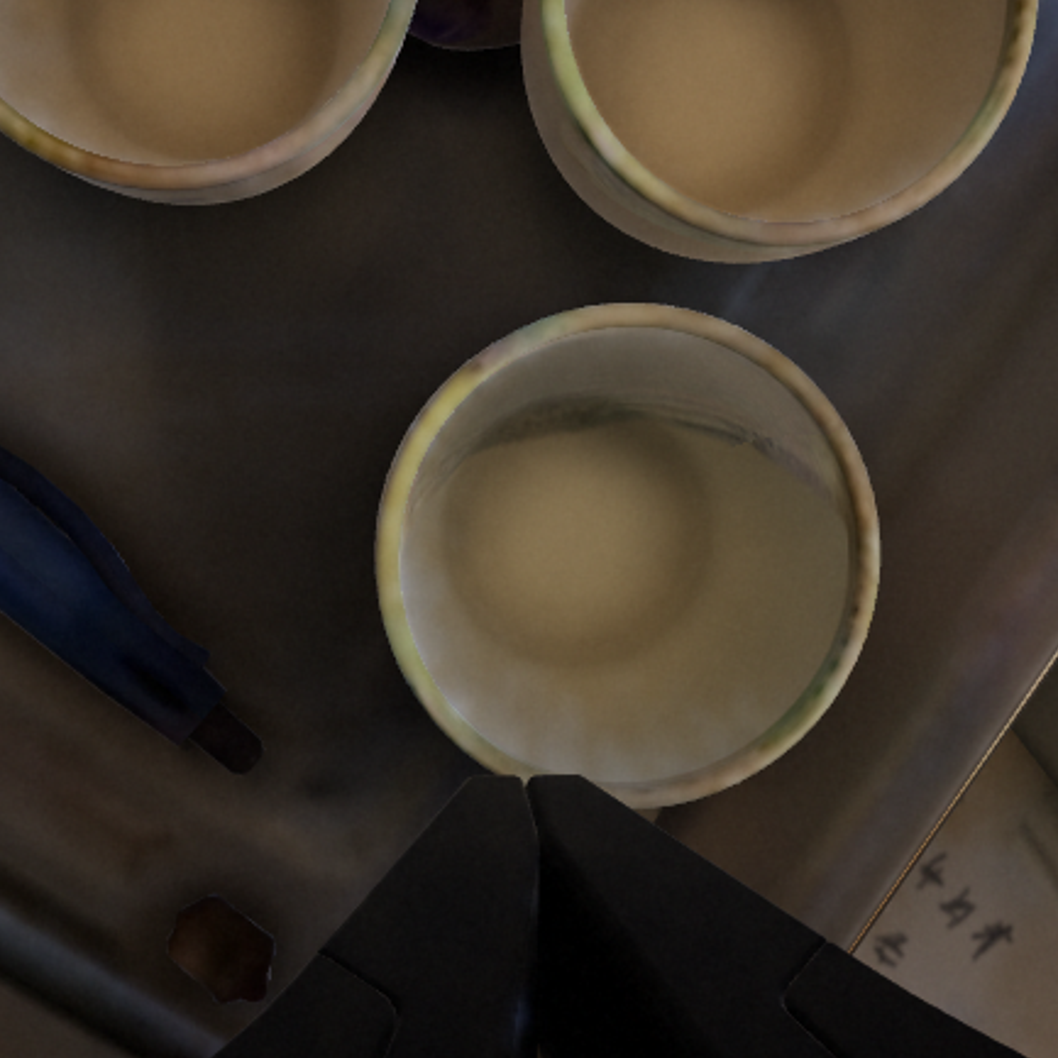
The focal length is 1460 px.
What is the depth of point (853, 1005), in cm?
6.8
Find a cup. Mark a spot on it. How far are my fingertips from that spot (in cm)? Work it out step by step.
Where the fingertips would meet: at (518, 843), depth ≈ 11.0 cm
Cup: at (546, 516), depth ≈ 21.1 cm
Forward = object depth - fingertip depth = 21.1 - 11.0 = 10.1 cm
Right of the fingertips ≈ 0.9 cm
Down from the fingertips ≈ -2.5 cm
Total distance = √(forward² + right² + down²) = √(10.1² + 0.9² + (-2.5)²) = 10.4 cm
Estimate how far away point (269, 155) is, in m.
0.160
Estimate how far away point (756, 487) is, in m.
0.197
